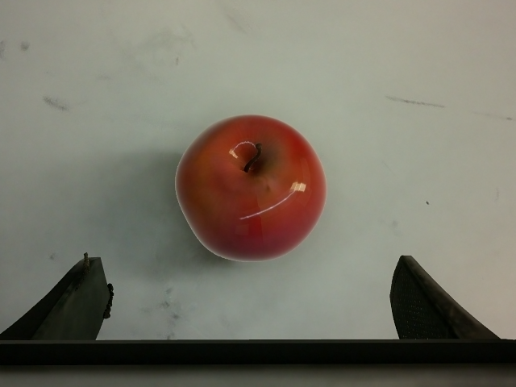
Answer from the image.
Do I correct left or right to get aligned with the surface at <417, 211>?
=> Right.
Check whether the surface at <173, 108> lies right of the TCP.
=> Nope.
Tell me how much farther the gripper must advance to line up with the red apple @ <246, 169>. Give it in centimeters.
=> 7.0 cm.
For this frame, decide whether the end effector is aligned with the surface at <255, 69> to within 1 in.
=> Yep.
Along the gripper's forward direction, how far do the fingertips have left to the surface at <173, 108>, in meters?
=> 0.174 m.
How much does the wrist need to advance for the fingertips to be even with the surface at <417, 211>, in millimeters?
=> 111 mm.
